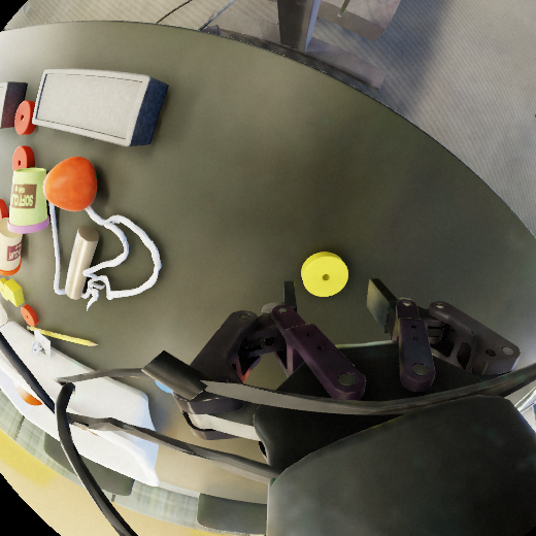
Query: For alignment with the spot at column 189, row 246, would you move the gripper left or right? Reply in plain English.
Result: Easy: left.
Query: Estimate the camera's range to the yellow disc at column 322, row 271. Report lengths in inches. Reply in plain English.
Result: I'd say 7.5 in.
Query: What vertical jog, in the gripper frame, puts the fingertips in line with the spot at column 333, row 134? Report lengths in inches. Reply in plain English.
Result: The gripper's vertical error to the spot at column 333, row 134, expressed in its own frame, is 4.2 in up.
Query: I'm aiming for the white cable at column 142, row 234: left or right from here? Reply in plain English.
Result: From what I can see, left.
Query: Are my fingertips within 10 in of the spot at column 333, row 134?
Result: Yep.
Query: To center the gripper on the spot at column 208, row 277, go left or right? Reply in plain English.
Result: Left for the spot at column 208, row 277.
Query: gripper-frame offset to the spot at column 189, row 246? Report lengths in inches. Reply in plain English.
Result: You'd move 4.4 in to the left, 0.9 in up and 1.3 in forward.
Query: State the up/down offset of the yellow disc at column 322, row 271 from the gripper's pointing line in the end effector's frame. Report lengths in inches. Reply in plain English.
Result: 0.2 in up in the tool frame.
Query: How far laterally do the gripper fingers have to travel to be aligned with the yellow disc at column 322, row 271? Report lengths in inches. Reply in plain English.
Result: About 0.2 in to the left.
